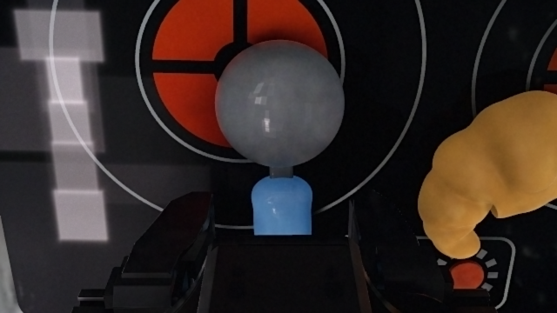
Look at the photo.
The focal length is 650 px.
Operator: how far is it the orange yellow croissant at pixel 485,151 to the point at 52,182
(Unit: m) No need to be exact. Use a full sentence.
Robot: The straight-line distance between the orange yellow croissant at pixel 485,151 and the point at 52,182 is 0.13m.
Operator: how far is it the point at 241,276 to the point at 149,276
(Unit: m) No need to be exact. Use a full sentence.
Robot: The straight-line distance between the point at 241,276 and the point at 149,276 is 0.04m.
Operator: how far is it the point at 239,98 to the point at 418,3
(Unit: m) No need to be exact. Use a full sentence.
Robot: The straight-line distance between the point at 239,98 and the point at 418,3 is 0.06m.
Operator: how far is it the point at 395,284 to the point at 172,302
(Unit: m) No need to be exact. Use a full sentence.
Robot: The straight-line distance between the point at 395,284 and the point at 172,302 is 0.05m.
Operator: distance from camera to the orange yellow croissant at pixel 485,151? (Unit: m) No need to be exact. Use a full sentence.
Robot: The estimated depth of the orange yellow croissant at pixel 485,151 from the camera is 0.18m.
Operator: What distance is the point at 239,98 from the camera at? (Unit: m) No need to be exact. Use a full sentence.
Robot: Along the camera's viewing axis, the point at 239,98 is 0.17m out.
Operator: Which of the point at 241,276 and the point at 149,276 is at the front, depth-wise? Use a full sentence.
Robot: Checking the point at 241,276 against the point at 149,276, the one with less depth is the point at 241,276.
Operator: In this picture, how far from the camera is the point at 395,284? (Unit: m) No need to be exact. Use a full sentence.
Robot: In this image, the depth of the point at 395,284 is roughly 0.14m.
